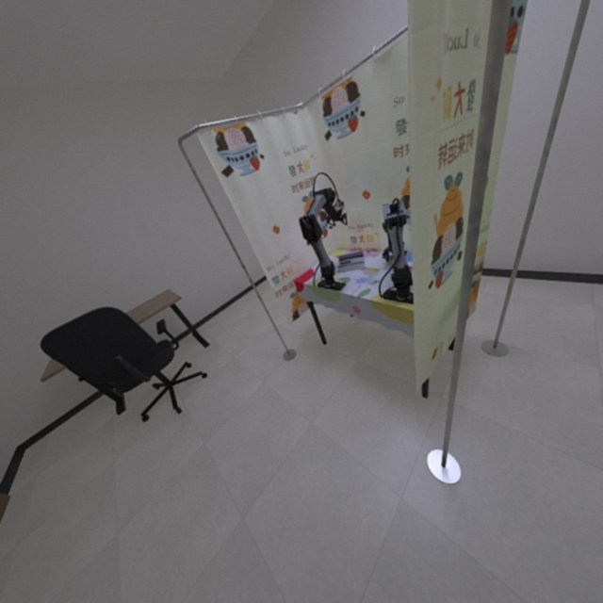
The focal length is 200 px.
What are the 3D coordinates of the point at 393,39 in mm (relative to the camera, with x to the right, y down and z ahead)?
(402, -1147, 884)

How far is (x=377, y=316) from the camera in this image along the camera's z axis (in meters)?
1.126

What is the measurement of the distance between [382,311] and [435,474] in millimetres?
837

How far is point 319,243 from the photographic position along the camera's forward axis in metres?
1.141

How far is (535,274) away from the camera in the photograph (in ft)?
5.788

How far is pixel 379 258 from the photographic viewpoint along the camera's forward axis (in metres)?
1.442

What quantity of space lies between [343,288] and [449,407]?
76.4 centimetres

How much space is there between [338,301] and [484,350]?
1.100 meters

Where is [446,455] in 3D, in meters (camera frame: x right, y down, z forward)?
(0.663, 0.706, 0.927)

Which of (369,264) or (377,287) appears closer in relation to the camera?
(377,287)

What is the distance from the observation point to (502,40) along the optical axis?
256 mm

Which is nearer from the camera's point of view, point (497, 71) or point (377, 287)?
point (497, 71)

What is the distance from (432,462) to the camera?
1.037m

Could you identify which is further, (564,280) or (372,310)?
(564,280)

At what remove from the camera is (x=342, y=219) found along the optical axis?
4.088ft

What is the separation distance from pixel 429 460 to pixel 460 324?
3.178 feet

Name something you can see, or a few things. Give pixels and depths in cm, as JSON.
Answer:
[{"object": "flat grey case", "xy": [349, 263], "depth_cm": 152.1}]

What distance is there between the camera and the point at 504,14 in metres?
0.245
